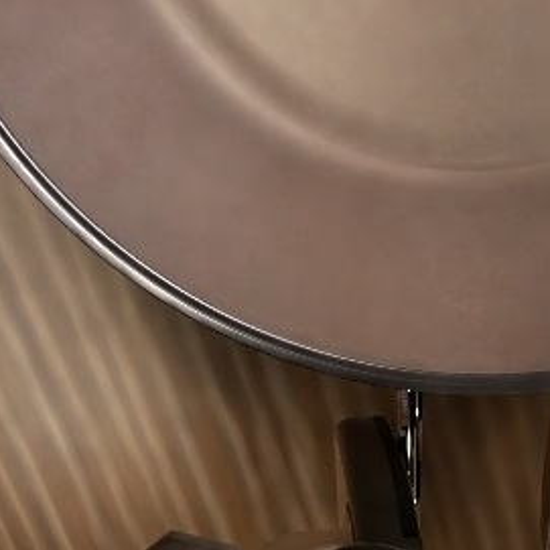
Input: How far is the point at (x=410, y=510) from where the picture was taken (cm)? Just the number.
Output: 14
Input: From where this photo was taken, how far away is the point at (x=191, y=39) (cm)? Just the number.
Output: 16
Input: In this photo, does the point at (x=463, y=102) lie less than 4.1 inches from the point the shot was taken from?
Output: no
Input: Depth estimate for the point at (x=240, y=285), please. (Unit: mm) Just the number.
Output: 147
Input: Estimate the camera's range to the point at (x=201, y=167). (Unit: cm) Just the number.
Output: 15
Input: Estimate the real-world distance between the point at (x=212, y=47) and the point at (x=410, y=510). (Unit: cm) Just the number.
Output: 6
